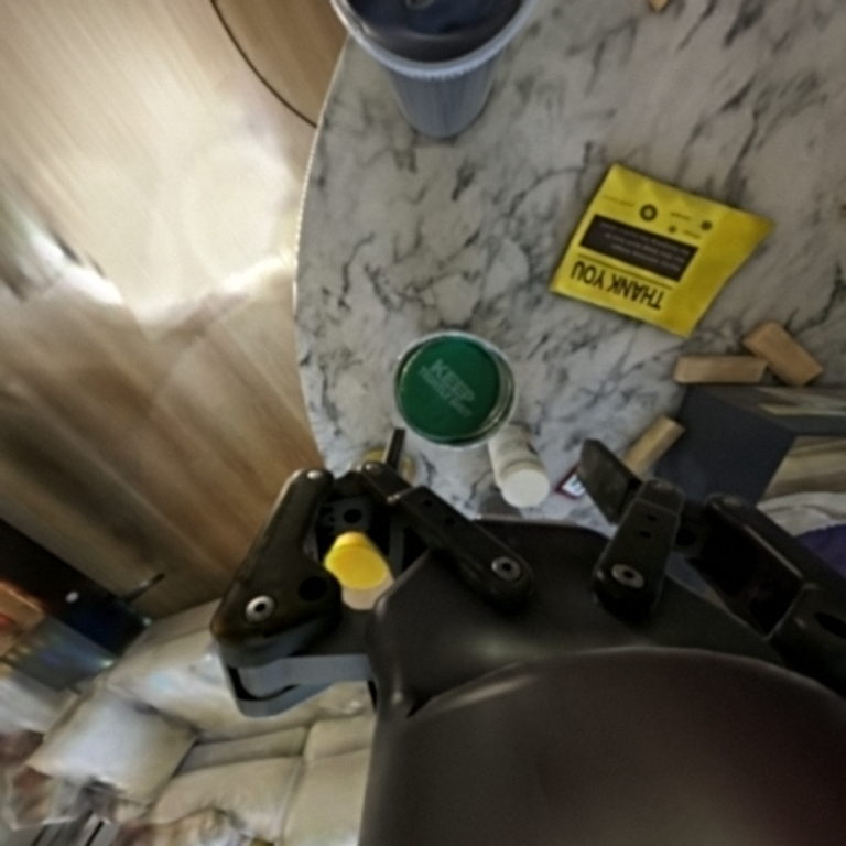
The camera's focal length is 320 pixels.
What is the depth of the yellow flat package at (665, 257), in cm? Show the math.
Physical span ≈ 14.1 cm
Endpoints: (579, 225), (725, 280)
Span in pixels = √((725 - 579)² + (280 - 225)²) = 156 px
Distance = focal length × physical span / span in pixels = 320 × 14.1 / 156 = 28.9 cm
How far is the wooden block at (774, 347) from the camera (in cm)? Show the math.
Physical span ≈ 7.8 cm
Endpoints: (755, 329), (809, 379)
Span in pixels = √((809 - 755)² + (379 - 329)²) = 74 px
Distance = focal length × physical span / span in pixels = 320 × 7.8 / 74 = 33.7 cm
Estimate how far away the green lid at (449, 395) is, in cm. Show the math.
Physical span ≈ 8.3 cm
Endpoints: (449, 337), (449, 439)
Span in pixels = 439 - 337 = 102 px
Distance = focal length × physical span / span in pixels = 320 × 8.3 / 102 = 26.0 cm
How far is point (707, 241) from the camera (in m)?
0.278
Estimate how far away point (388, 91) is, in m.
0.267
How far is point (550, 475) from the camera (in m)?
0.409
